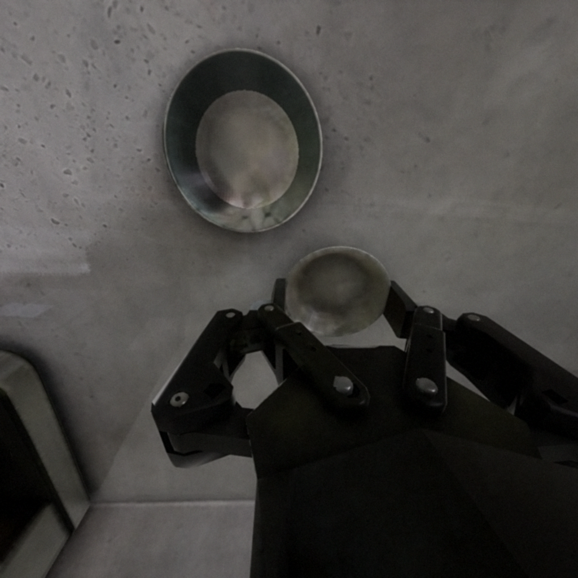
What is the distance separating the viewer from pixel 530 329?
9.19 inches

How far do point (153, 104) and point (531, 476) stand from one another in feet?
0.71

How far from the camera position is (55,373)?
0.23 metres

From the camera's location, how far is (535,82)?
0.494ft

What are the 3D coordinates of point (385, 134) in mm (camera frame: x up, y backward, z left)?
(102, -159, -64)

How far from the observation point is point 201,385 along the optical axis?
7.7 cm

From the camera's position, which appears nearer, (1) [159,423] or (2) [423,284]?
(1) [159,423]

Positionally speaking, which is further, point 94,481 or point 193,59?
point 94,481

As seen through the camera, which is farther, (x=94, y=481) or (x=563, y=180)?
(x=94, y=481)

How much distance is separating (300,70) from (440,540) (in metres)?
0.20

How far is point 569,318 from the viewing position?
0.23 meters

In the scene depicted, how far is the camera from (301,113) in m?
0.13

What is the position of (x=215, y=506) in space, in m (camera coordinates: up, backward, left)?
(-0.297, -0.328, 0.101)

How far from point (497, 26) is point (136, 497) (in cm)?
57.0

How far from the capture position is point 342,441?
6.3cm

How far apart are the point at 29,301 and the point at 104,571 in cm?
31.4

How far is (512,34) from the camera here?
14.0 cm

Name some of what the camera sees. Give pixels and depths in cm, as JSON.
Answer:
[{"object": "small dish", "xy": [347, 307], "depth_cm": 17.9}]
